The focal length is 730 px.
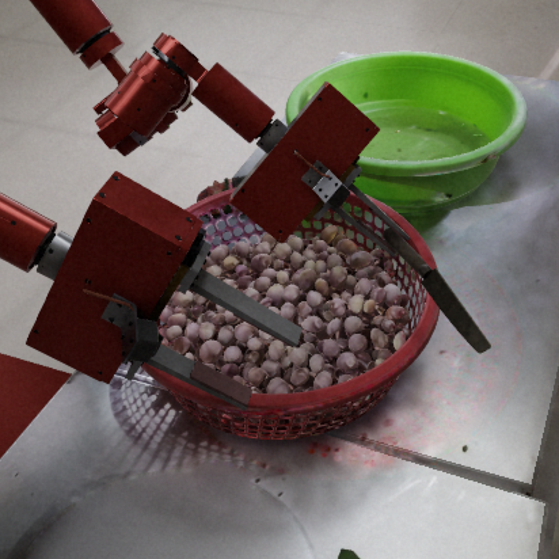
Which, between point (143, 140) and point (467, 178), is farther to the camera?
point (467, 178)

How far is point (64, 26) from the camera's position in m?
0.970

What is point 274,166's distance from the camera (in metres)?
0.778

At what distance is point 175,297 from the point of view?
0.942 metres

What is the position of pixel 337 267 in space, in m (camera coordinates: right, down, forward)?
(0.072, -0.014, 0.903)

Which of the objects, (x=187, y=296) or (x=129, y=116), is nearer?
(x=129, y=116)

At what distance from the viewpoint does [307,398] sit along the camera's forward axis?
742 millimetres

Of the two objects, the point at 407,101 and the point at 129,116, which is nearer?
the point at 129,116

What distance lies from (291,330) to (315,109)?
0.287 meters

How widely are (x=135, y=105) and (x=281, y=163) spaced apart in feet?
0.516

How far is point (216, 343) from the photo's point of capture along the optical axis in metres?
0.880

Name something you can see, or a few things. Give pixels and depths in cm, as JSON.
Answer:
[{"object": "small knife", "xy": [426, 273], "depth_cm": 76.3}, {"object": "red plastic basket", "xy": [296, 403], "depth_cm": 73.9}]

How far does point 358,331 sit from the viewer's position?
875mm

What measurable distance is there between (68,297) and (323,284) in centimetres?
38.7

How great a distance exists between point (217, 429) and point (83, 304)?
340 mm

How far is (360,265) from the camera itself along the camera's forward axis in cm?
91.8

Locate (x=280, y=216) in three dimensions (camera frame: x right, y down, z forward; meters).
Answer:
(0.001, -0.068, 0.793)

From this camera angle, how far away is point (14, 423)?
53.45 inches
